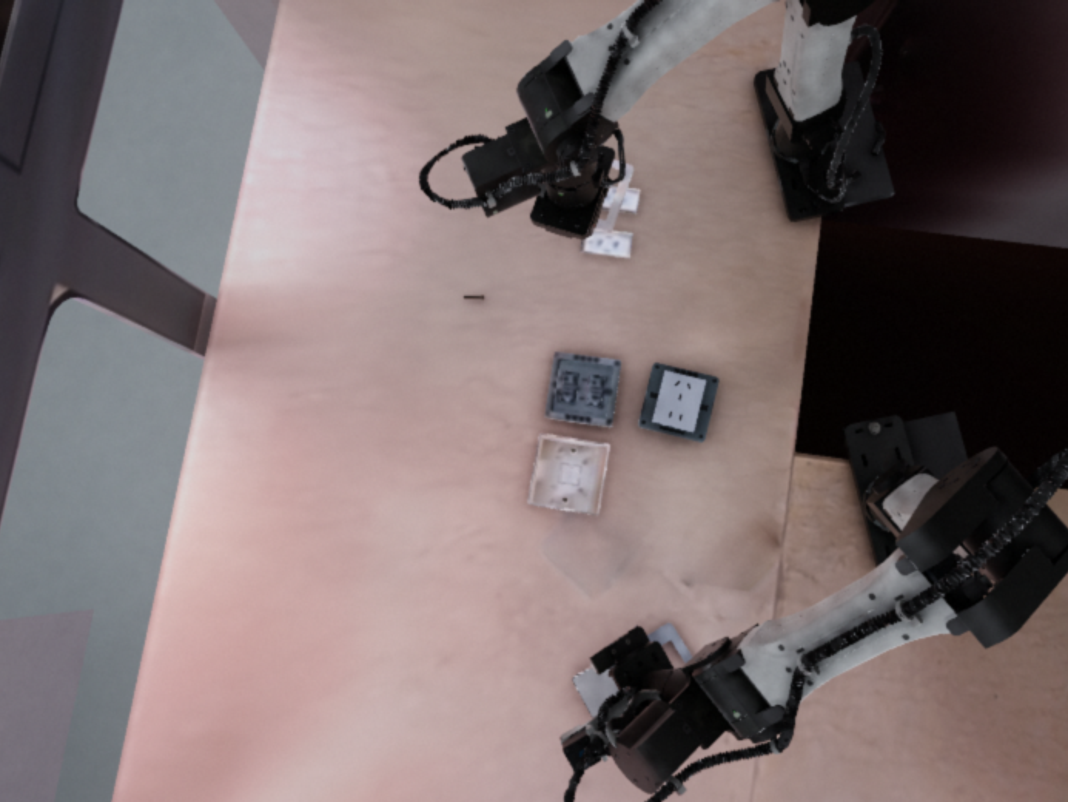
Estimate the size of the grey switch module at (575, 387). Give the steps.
Physical span ≈ 8.3 cm
Endpoints: (549, 384), (616, 394)
Apparent span = √((616 − 549)² + (394 − 384)²) = 68 px
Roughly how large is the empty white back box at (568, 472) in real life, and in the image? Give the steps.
Physical span ≈ 8.9 cm
Endpoints: (562, 510), (574, 438)
Apparent span = √((574 − 562)² + (510 − 438)²) = 73 px
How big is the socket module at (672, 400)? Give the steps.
Physical span ≈ 8.1 cm
Endpoints: (645, 394), (711, 410)
Apparent span = √((711 − 645)² + (410 − 394)²) = 68 px
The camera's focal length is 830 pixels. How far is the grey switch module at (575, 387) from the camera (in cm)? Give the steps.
Distance from the camera = focal length × physical span / apparent span = 830 × 8.3 / 68 = 101.3 cm
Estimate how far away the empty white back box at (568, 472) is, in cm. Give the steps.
Distance from the camera = focal length × physical span / apparent span = 830 × 8.9 / 73 = 101.2 cm
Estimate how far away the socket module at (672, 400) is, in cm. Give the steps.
Distance from the camera = focal length × physical span / apparent span = 830 × 8.1 / 68 = 98.9 cm
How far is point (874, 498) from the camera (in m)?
0.865
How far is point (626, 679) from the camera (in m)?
0.849
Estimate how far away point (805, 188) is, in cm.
102.8
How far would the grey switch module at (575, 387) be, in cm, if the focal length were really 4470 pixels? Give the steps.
Distance from the camera = focal length × physical span / apparent span = 4470 × 8.3 / 68 = 545.6 cm
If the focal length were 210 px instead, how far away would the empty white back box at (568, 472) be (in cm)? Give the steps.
Distance from the camera = focal length × physical span / apparent span = 210 × 8.9 / 73 = 25.6 cm
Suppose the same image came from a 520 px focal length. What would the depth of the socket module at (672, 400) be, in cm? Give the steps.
Distance from the camera = focal length × physical span / apparent span = 520 × 8.1 / 68 = 61.9 cm
